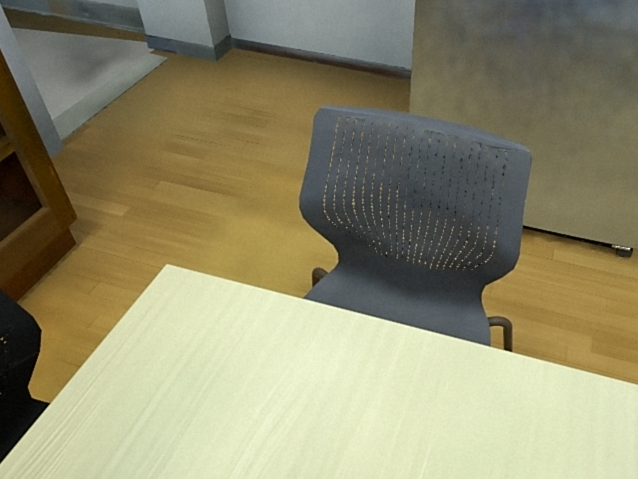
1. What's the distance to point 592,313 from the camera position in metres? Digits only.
1.72
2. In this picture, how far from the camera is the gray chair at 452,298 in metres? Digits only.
1.27
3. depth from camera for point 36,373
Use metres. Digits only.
1.74
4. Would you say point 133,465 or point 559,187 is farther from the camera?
point 559,187
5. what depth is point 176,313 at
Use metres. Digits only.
0.95
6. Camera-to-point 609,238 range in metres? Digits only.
1.83
